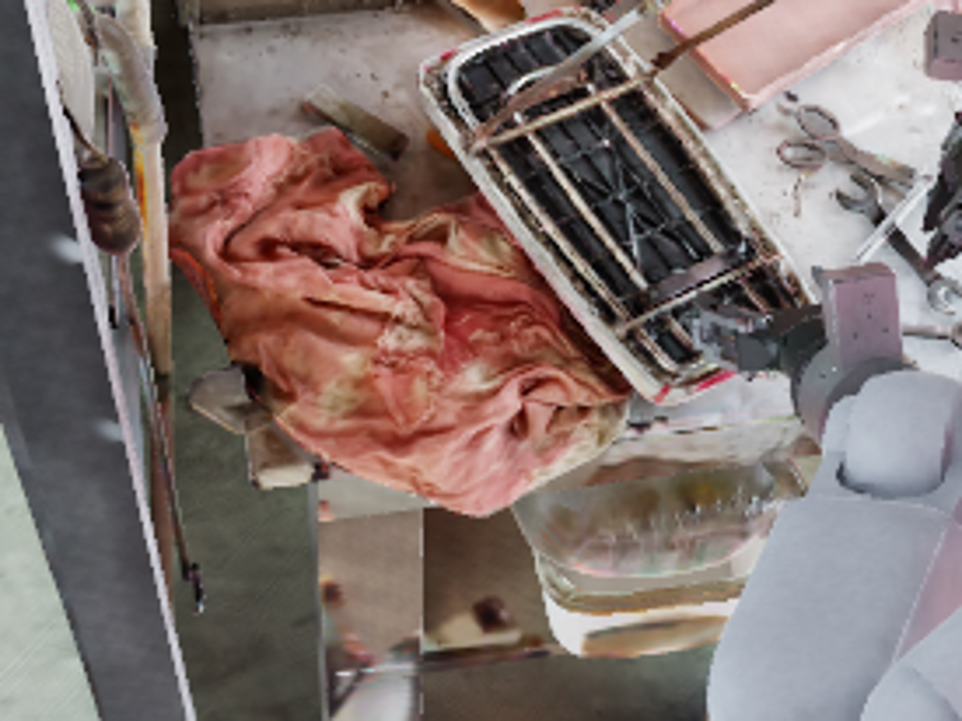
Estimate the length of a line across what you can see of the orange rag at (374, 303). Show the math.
Physical size ~ 35.0 cm
Edge pixels: (244, 138), (524, 493)
Size in pixels = sqrt((524 - 244)**2 + (493 - 138)**2) = 452 px
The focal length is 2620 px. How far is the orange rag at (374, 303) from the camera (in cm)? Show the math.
Distance from the camera = focal length * physical size / size in pixels = 2620 * 35.0 / 452 = 202.9 cm
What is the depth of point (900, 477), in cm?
142.6
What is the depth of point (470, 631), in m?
2.225
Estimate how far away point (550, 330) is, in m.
1.899
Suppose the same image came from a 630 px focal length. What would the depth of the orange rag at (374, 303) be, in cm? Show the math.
Distance from the camera = focal length * physical size / size in pixels = 630 * 35.0 / 452 = 48.8 cm
